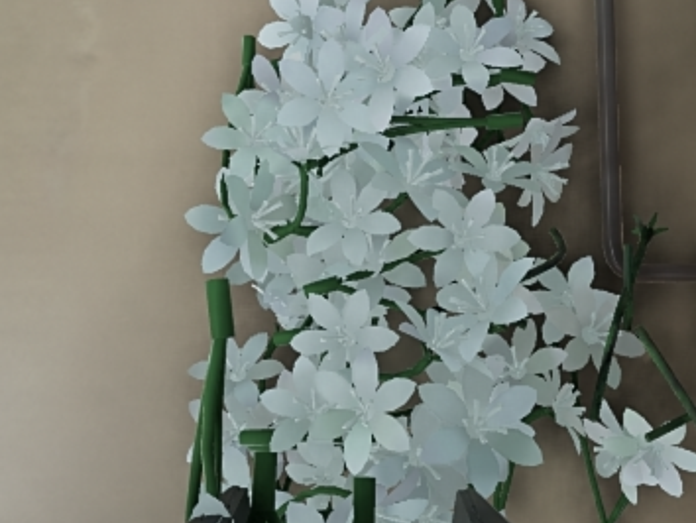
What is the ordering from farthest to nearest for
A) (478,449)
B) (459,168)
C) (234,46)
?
1. (234,46)
2. (459,168)
3. (478,449)

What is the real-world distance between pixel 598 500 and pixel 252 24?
176 millimetres

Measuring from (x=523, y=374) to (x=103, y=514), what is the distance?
0.438 feet

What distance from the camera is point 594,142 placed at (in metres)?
0.26

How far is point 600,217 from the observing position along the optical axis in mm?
264

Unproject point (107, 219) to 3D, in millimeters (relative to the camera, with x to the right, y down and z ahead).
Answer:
(-74, -13, 269)

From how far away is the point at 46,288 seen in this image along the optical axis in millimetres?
270

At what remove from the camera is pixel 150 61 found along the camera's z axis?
0.27 metres

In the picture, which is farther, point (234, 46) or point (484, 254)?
point (234, 46)

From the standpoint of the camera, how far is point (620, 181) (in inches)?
10.22

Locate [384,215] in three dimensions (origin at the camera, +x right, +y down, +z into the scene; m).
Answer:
(0.009, -0.012, 0.216)

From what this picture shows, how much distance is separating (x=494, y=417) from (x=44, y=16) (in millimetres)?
184

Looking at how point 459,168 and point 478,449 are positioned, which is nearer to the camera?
point 478,449

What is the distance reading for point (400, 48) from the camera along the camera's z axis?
0.695 feet

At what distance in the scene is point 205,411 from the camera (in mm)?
132

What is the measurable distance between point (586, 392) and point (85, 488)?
0.507 feet

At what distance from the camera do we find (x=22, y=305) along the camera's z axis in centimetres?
27.0
